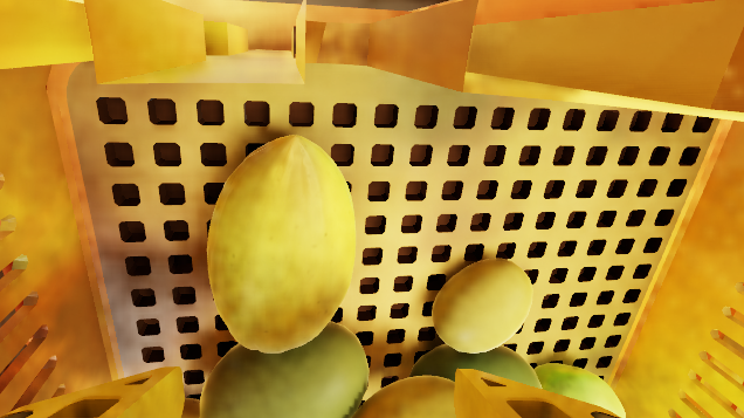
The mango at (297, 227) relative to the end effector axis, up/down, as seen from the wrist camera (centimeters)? 4.5 cm up.
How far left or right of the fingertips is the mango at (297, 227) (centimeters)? 0.7 cm to the left.
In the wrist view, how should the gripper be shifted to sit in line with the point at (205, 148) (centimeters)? 5.5 cm to the left; 6.6 cm up.
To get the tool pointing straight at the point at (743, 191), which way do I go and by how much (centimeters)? 21.4 cm to the right; 4.2 cm up.
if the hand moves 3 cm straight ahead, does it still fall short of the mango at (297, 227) Nope.
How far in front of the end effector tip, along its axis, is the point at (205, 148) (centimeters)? Approximately 6.5 cm.
